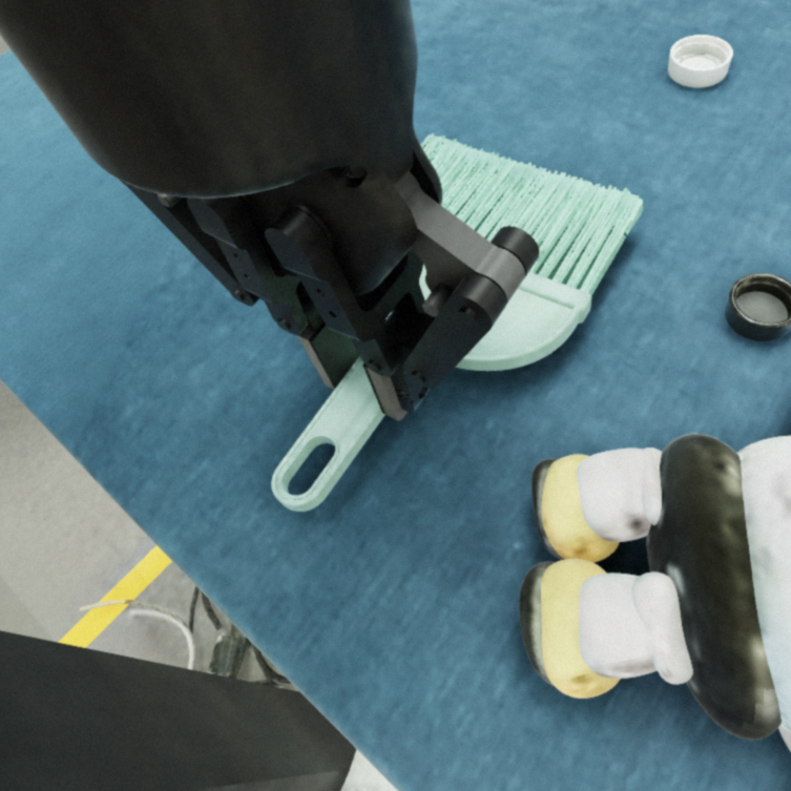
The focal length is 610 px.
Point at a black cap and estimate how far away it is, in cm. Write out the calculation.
Pixel: (778, 302)
Endpoints: (752, 340), (774, 275)
Size in pixels = sqrt((774 - 752)**2 + (340 - 275)**2) = 69 px
Physical size ~ 2.9 cm
Depth = focal length * physical size / size in pixels = 610 * 2.9 / 69 = 25.6 cm
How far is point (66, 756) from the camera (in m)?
0.32
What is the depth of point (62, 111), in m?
0.11
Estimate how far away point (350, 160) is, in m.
0.12
